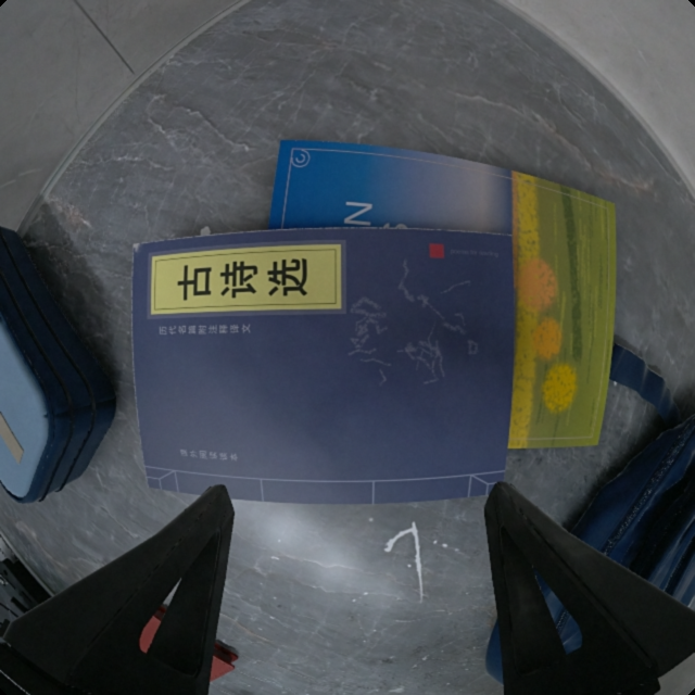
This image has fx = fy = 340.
The distance from the camera to the dark blue book at pixel 276,393 is six inches.
The distance from the camera to pixel 595,351 is six inches.
The distance from the camera to pixel 653,172 is six inches.
The distance from the camera to pixel 130,437 is seven inches.
